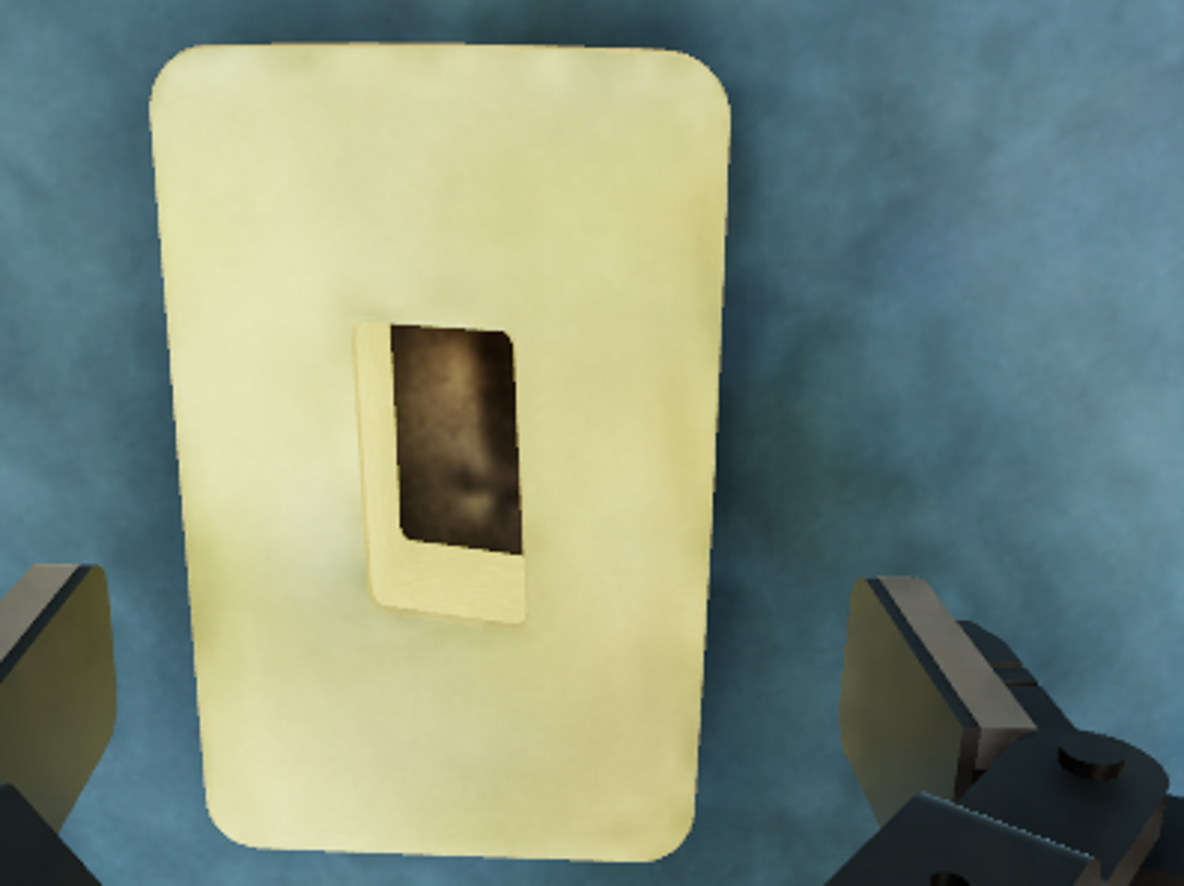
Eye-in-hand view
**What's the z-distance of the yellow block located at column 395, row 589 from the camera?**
17.9 centimeters

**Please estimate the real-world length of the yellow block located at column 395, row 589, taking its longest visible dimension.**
10.8 centimeters

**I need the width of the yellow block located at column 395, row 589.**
6.9 centimeters

